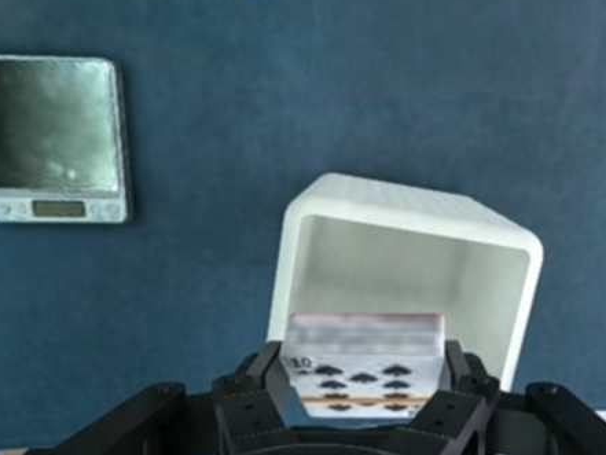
Question: What depth does the camera see the digital scale @ (29, 121) at (centimeters)? A rough figure will do.
Answer: 44 centimeters

Question: What depth would a depth sensor at the camera report for pixel (553, 223) (centimeters)? A rough figure will do.
Answer: 43 centimeters

Question: Report the depth value at pixel (69, 150). (in centimeters) A rough figure will do.
Answer: 44 centimeters

